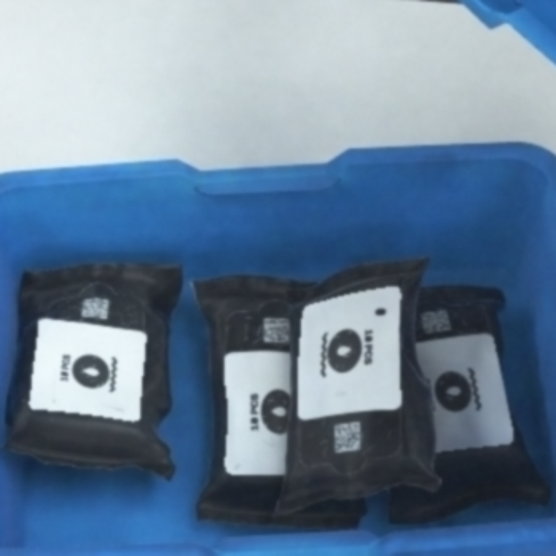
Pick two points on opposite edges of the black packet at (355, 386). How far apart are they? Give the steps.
Actual size ≈ 6.8 cm
Edge pixels: (290, 390), (426, 383)
Apparent size = √((426 - 290)² + (390 - 383)²) = 136 px
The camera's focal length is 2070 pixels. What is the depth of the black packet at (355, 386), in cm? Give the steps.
Distance = focal length · actual size / apparent size = 2070 · 6.8 / 136 = 103.5 cm
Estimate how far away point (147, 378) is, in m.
1.051
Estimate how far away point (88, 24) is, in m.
1.256
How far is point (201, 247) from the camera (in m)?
1.114
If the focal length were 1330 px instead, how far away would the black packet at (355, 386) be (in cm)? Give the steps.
Distance = focal length · actual size / apparent size = 1330 · 6.8 / 136 = 66.5 cm
